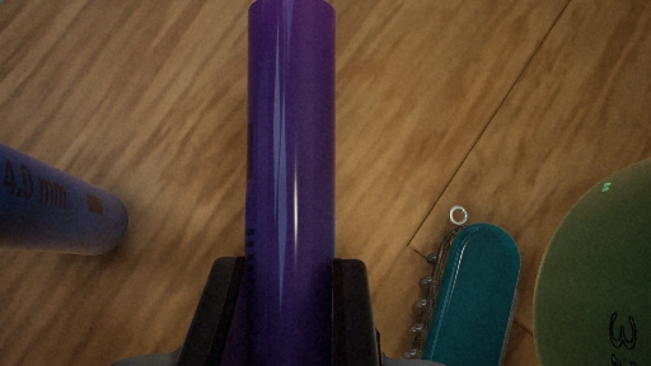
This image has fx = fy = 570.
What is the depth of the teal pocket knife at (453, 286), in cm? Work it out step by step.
Real size ~ 2.7 cm
Edges: (419, 279), (517, 301)
Apparent size = sqrt((517 - 419)**2 + (301 - 279)**2) = 100 px
Depth = focal length * real size / apparent size = 570 * 2.7 / 100 = 15.4 cm
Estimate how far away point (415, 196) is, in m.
0.168
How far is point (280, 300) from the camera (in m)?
0.102
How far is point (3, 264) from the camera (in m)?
0.154
